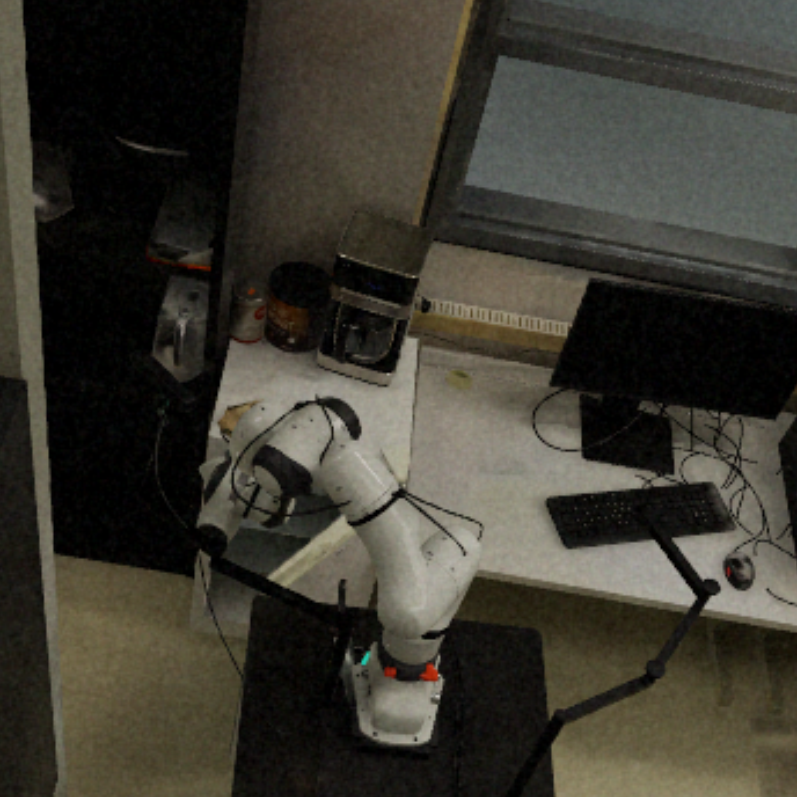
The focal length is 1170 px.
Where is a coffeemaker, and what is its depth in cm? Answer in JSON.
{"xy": [362, 272], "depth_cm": 267.2}
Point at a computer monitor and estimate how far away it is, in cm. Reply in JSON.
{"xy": [673, 332], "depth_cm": 280.7}
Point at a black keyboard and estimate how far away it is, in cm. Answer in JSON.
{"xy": [594, 515], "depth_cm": 290.5}
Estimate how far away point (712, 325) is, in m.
2.786
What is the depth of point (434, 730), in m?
2.283
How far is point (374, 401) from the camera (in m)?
2.889
